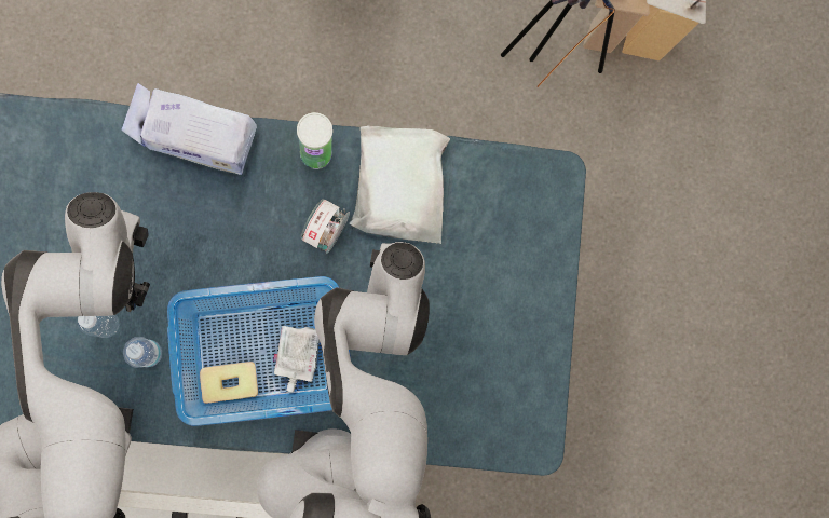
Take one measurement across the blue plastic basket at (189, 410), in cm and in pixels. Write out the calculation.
Actual span: about 26.6 cm
Edges: (249, 283), (263, 418)
Span in pixels = sqrt((263 - 249)^2 + (418 - 283)^2) = 136 px
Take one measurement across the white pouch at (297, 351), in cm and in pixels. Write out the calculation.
Actual span: about 11.3 cm
Edges: (292, 383), (301, 329)
Span in pixels = sqrt((301 - 292)^2 + (383 - 329)^2) = 55 px
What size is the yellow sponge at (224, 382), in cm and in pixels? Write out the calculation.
Actual span: about 11.3 cm
Edges: (200, 386), (256, 378)
Span in pixels = sqrt((256 - 200)^2 + (386 - 378)^2) = 57 px
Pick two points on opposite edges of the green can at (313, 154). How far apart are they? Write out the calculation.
Actual span: about 6.7 cm
Edges: (300, 154), (332, 154)
Span in pixels = 332 - 300 = 32 px
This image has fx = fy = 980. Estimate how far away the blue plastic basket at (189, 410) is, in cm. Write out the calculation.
Depth = focal length * actual span / span in pixels = 980 * 26.6 / 136 = 191.7 cm
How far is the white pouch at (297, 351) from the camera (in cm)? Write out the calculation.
Depth = focal length * actual span / span in pixels = 980 * 11.3 / 55 = 201.3 cm
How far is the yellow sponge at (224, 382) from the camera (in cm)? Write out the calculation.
Depth = focal length * actual span / span in pixels = 980 * 11.3 / 57 = 194.3 cm
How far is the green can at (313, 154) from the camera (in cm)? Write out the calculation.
Depth = focal length * actual span / span in pixels = 980 * 6.7 / 32 = 205.2 cm
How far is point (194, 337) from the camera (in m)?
2.003
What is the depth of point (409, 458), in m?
1.323
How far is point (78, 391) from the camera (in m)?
1.343
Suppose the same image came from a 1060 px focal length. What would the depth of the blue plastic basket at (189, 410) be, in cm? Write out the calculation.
Depth = focal length * actual span / span in pixels = 1060 * 26.6 / 136 = 207.3 cm
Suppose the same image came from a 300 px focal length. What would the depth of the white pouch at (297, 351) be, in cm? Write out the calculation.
Depth = focal length * actual span / span in pixels = 300 * 11.3 / 55 = 61.6 cm
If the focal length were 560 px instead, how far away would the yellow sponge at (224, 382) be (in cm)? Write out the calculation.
Depth = focal length * actual span / span in pixels = 560 * 11.3 / 57 = 111.0 cm
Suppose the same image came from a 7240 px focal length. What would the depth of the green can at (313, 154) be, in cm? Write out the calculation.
Depth = focal length * actual span / span in pixels = 7240 * 6.7 / 32 = 1515.9 cm
